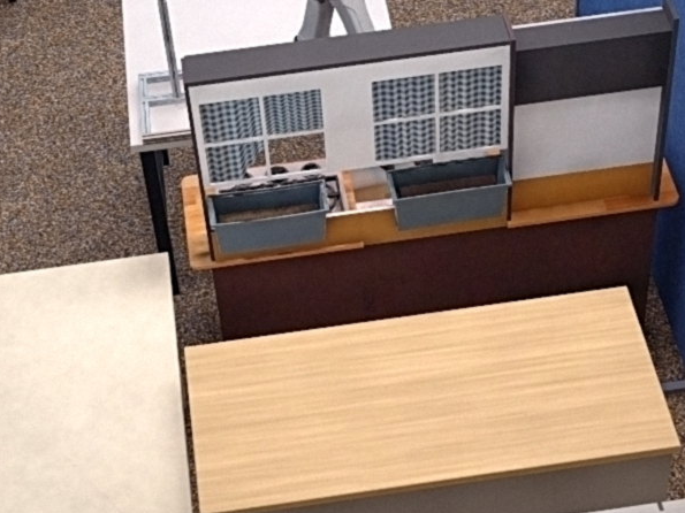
Operator: What is the direct line distance between the blue-grey bin @ x=229, y=201 and the trough @ x=436, y=213? I need it in feet.
Robot: Approx. 1.5 ft.
Operator: What's the z-distance of the blue-grey bin @ x=229, y=201 from the camera? I need it in feet.
Robot: Approx. 12.2 ft.
Operator: How far away from the viewer does the trough @ x=436, y=213 sit? I need it in feet.
Robot: Approx. 12.3 ft.
Operator: The surface at x=99, y=229 vs the surface at x=511, y=272, which is nearer the lens?
Robot: The surface at x=511, y=272.
